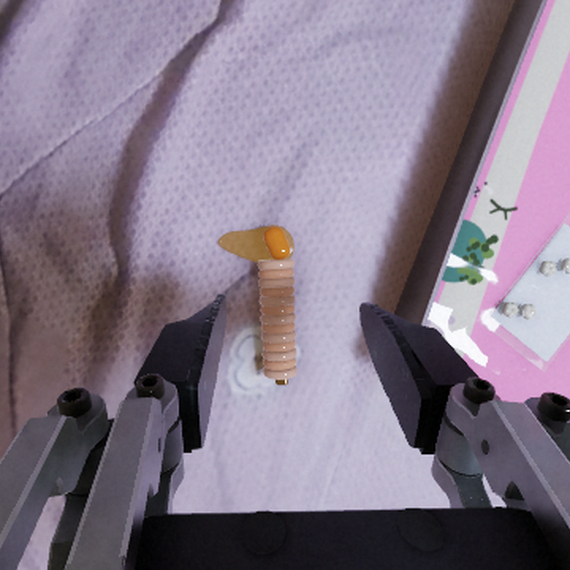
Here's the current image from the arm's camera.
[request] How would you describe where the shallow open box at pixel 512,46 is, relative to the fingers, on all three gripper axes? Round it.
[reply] Right: 11 centimetres, then up: 10 centimetres, then forward: 7 centimetres.
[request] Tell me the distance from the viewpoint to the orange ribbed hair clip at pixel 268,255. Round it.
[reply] Approx. 18 centimetres.
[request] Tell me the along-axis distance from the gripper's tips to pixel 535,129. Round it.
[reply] Approx. 8 centimetres.
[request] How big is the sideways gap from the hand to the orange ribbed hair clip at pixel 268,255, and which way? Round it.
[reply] Left: 1 centimetre.
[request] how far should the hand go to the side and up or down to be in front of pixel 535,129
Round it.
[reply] Right: 13 centimetres, then up: 6 centimetres.
